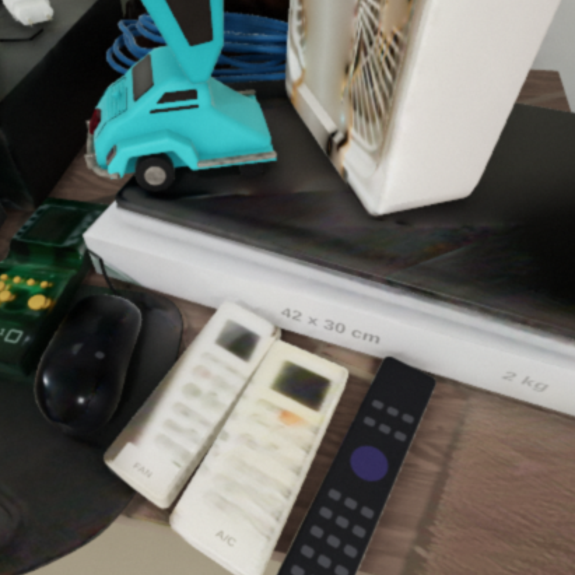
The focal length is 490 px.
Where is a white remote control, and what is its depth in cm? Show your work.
Position in the image: (181, 420)
Edges: (132, 486), (258, 314)
Apparent span = √((258 - 132)² + (486 - 314)²) = 213 px
Actual span ≈ 14.8 cm
Depth = focal length · actual span / apparent span = 490 · 14.8 / 213 = 34.0 cm
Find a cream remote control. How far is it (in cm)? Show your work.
Position in the image: (283, 407)
Edges: (211, 557), (301, 350)
Apparent span = √((301 - 211)² + (557 - 350)²) = 226 px
Actual span ≈ 14.6 cm
Depth = focal length · actual span / apparent span = 490 · 14.6 / 226 = 31.7 cm
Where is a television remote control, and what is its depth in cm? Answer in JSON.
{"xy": [354, 515], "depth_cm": 27.7}
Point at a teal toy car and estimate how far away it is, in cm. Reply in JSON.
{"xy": [168, 111], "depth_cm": 34.0}
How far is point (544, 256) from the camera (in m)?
0.321
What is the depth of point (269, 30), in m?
0.488
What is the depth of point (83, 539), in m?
0.290
